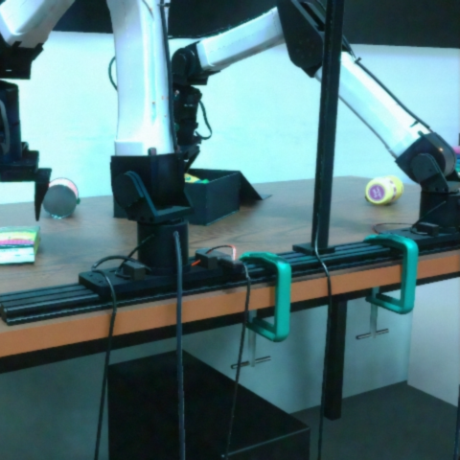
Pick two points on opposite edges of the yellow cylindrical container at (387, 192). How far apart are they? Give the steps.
Actual span ≈ 5.7 cm
Edge pixels: (381, 177), (386, 203)
Span in the image = √((386 - 381)² + (203 - 177)²) = 26 px
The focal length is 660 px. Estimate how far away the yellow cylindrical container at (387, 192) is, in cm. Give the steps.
Distance = focal length × actual span / span in the image = 660 × 5.7 / 26 = 144.7 cm
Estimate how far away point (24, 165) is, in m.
0.94
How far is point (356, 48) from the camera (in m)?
1.94
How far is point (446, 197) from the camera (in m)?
1.00
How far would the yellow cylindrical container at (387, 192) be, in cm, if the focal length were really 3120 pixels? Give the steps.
Distance = focal length × actual span / span in the image = 3120 × 5.7 / 26 = 684.0 cm
